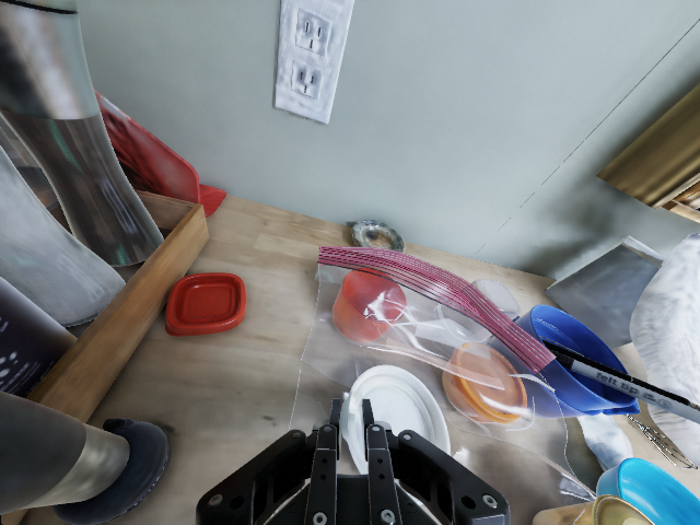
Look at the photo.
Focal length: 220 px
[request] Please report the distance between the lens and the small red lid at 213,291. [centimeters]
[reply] approximately 23.5 cm
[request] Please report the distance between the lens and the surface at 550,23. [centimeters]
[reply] approximately 23.0 cm
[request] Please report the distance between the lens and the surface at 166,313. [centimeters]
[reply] approximately 20.1 cm
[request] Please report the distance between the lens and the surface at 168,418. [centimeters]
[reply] approximately 16.4 cm
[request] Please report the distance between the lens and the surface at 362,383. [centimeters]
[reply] approximately 21.4 cm
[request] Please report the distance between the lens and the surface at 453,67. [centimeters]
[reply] approximately 25.3 cm
